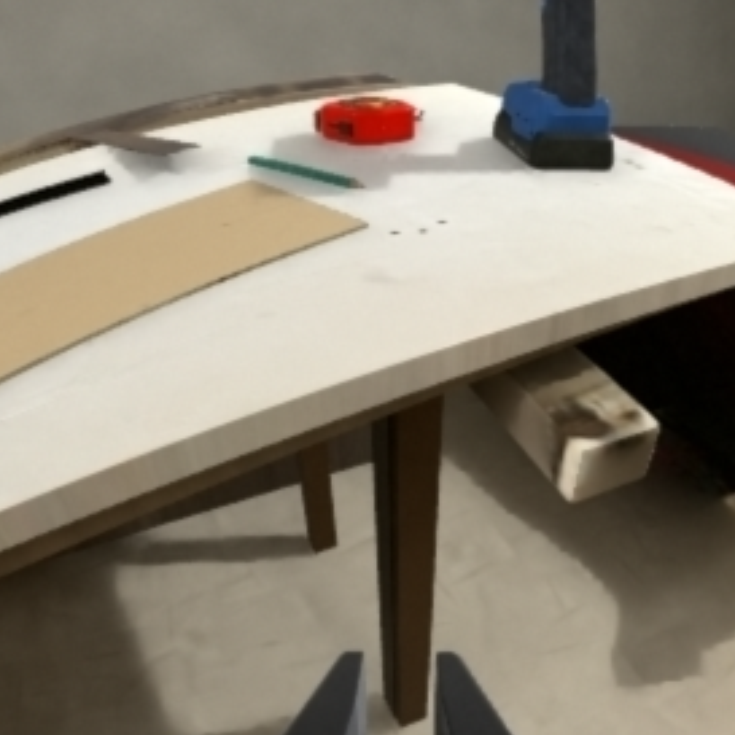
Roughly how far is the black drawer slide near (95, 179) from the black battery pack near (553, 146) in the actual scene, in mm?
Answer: Approx. 375 mm.
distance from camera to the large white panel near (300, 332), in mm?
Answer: Approx. 329 mm.
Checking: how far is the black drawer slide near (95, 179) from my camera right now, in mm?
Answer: Approx. 547 mm.
